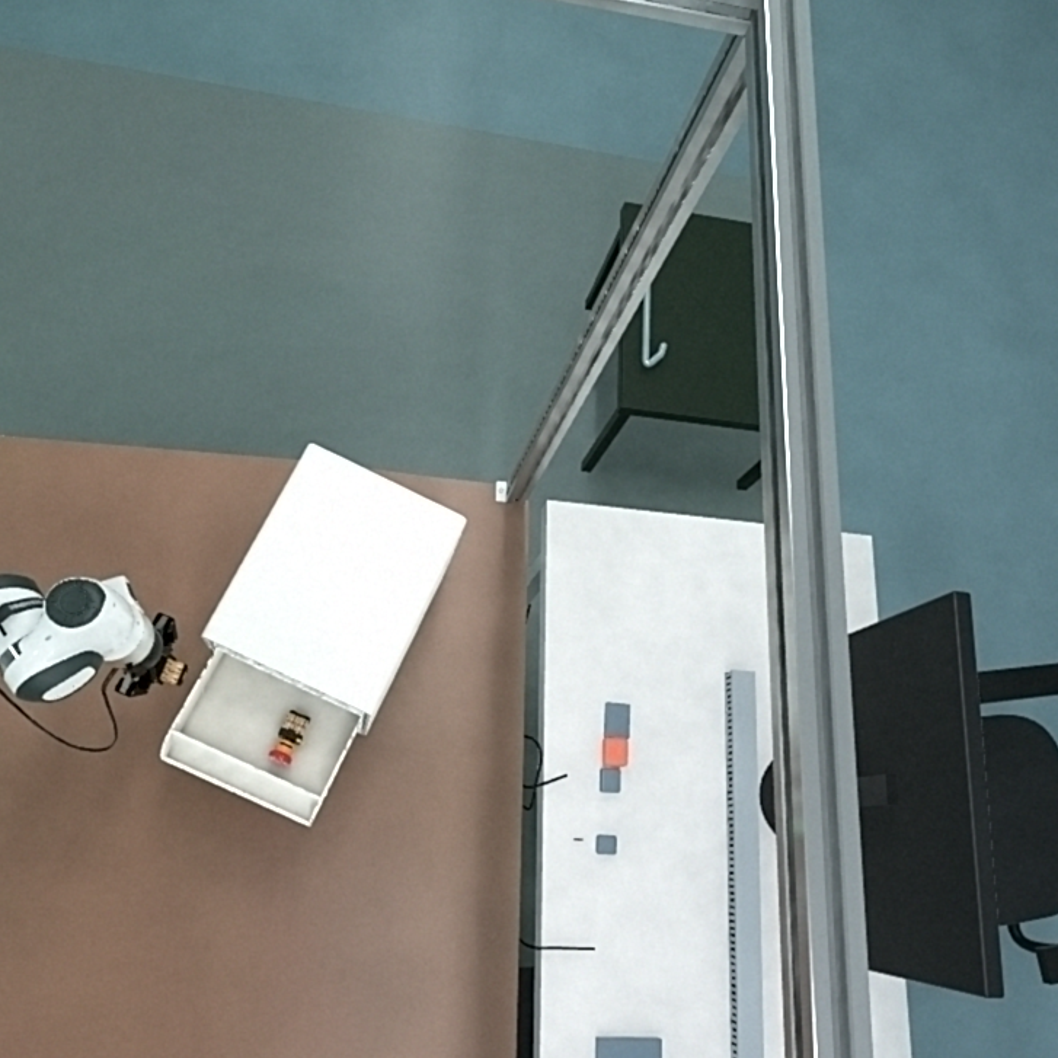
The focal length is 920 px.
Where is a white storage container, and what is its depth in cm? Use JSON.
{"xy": [347, 537], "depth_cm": 146.7}
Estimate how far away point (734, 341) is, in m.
2.39
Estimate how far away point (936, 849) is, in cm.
142.5
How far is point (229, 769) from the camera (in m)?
1.47
